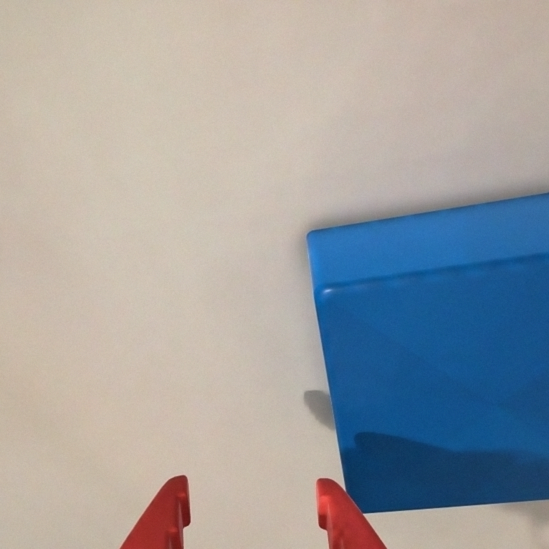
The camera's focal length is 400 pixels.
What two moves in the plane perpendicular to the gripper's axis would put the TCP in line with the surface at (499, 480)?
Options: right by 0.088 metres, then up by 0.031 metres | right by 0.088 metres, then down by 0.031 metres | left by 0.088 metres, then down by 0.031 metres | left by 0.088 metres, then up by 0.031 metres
right by 0.088 metres, then down by 0.031 metres
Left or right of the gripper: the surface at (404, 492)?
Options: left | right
right
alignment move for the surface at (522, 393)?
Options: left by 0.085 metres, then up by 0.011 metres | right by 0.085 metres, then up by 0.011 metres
right by 0.085 metres, then up by 0.011 metres
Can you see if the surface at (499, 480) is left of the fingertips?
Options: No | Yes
No
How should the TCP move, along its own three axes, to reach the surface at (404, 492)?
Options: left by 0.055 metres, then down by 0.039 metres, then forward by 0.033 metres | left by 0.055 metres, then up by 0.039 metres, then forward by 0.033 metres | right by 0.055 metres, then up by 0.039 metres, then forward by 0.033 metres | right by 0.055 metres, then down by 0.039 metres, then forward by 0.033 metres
right by 0.055 metres, then down by 0.039 metres, then forward by 0.033 metres
